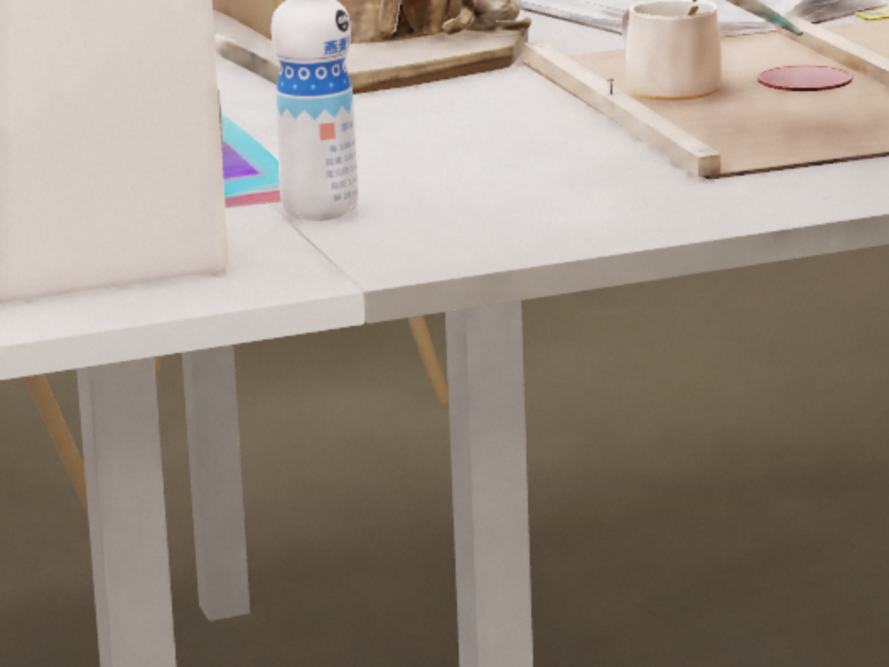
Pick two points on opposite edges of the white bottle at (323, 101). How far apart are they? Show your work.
Physical size: about 6.1 cm
Edges: (276, 104), (354, 100)
Size in the image = sqrt((354 - 276)^2 + (104 - 100)^2) = 78 px
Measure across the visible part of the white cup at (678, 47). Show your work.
Physical size: about 8.7 cm
Edges: (626, 53), (720, 44)
Size in the image = sqrt((720 - 626)^2 + (53 - 44)^2) = 94 px
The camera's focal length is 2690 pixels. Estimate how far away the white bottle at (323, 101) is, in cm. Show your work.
Depth = focal length * physical size / size in the image = 2690 * 6.1 / 78 = 210.4 cm
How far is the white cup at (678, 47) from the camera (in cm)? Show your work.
Depth = focal length * physical size / size in the image = 2690 * 8.7 / 94 = 249.0 cm
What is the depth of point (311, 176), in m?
2.129
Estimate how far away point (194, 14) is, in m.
1.970
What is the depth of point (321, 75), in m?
2.114
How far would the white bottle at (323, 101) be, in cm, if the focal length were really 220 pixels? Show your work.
Depth = focal length * physical size / size in the image = 220 * 6.1 / 78 = 17.2 cm
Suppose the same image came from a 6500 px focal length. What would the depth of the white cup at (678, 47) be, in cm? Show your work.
Depth = focal length * physical size / size in the image = 6500 * 8.7 / 94 = 601.6 cm
